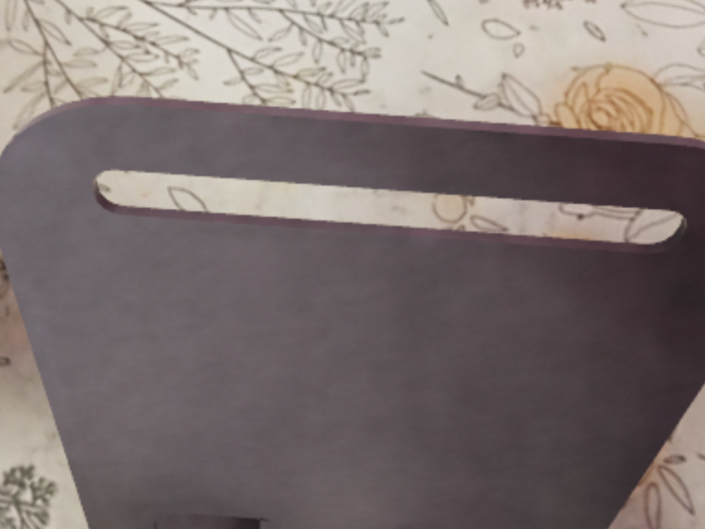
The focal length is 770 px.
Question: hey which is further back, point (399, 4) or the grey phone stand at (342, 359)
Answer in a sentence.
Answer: Between point (399, 4) and the grey phone stand at (342, 359), the more distant from the lens is point (399, 4).

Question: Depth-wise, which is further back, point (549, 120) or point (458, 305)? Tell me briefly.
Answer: For point (549, 120) versus point (458, 305), the deeper object is point (549, 120).

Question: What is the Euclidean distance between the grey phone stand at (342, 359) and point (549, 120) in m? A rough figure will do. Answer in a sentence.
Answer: Measured in 3D, the distance from the grey phone stand at (342, 359) to point (549, 120) is 0.13 m.

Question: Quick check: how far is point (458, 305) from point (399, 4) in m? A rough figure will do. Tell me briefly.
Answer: The straight-line distance between point (458, 305) and point (399, 4) is 0.13 m.

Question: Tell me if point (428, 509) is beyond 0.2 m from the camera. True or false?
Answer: False

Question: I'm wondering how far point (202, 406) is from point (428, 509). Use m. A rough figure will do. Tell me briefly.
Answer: The straight-line distance between point (428, 509) and point (202, 406) is 0.03 m.

